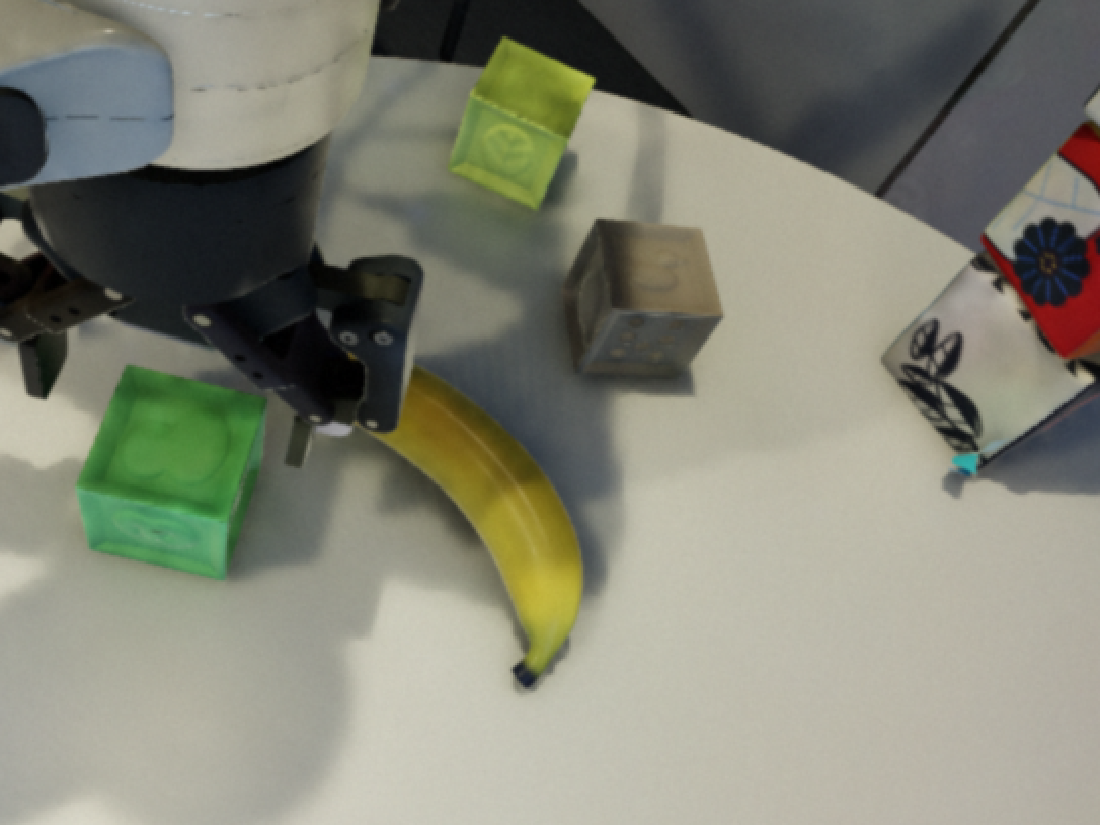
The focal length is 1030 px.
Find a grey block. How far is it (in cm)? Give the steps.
Position in the image: (655, 329)
Edges: (637, 376), (647, 223)
Span in the image = √((647 − 637)² + (376 − 223)²) = 153 px
Actual span ≈ 7.4 cm
Depth = focal length × actual span ÷ span in the image = 1030 × 7.4 ÷ 153 = 49.8 cm
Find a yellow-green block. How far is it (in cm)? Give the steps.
Position in the image: (497, 122)
Edges: (488, 188), (547, 56)
Span in the image = √((547 − 488)² + (188 − 56)²) = 145 px
Actual span ≈ 7.4 cm
Depth = focal length × actual span ÷ span in the image = 1030 × 7.4 ÷ 145 = 52.6 cm
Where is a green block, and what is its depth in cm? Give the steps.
Position in the image: (154, 451)
Edges: (146, 563), (192, 379)
Span in the image = √((192 − 146)² + (563 − 379)²) = 190 px
Actual span ≈ 7.5 cm
Depth = focal length × actual span ÷ span in the image = 1030 × 7.5 ÷ 190 = 40.7 cm
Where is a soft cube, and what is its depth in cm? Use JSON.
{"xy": [1098, 217], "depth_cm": 44.1}
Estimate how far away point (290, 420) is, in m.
0.450
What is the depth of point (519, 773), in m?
0.393
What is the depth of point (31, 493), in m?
0.405
